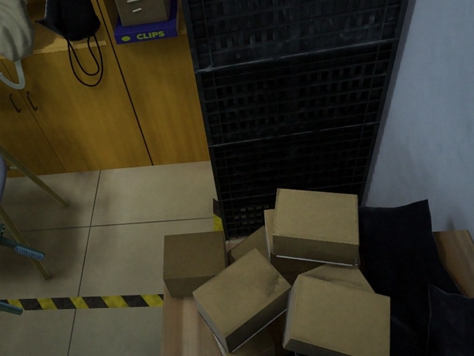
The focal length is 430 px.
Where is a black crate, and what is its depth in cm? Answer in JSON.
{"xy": [272, 93], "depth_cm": 141.2}
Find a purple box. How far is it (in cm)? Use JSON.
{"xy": [131, 34], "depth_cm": 147.1}
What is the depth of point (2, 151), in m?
1.462
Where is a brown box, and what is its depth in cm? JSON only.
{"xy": [325, 220], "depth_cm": 67.0}
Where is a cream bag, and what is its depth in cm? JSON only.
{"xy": [15, 22], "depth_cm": 149.9}
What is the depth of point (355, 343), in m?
0.563
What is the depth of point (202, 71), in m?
1.106
